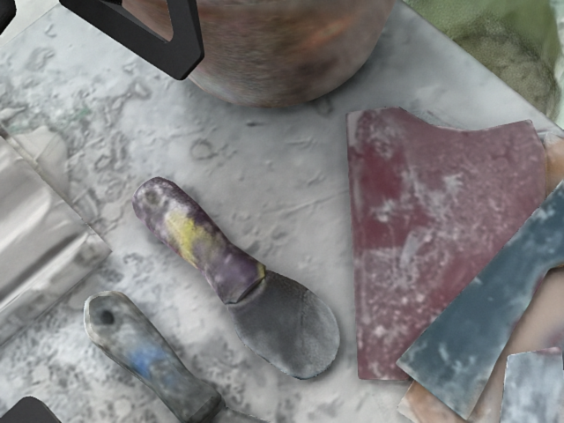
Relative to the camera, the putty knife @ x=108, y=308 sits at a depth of 0.569 m.
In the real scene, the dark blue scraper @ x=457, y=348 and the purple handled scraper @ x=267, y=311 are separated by 0.118 m, point to point.
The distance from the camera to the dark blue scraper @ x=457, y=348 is 0.556 m.
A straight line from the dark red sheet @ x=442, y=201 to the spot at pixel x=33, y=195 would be 0.271 m long.
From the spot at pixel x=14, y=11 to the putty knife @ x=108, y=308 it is 0.324 m.
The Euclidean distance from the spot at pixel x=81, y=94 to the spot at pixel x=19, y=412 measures 0.297 m.
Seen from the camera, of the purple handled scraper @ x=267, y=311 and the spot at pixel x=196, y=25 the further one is the purple handled scraper @ x=267, y=311.
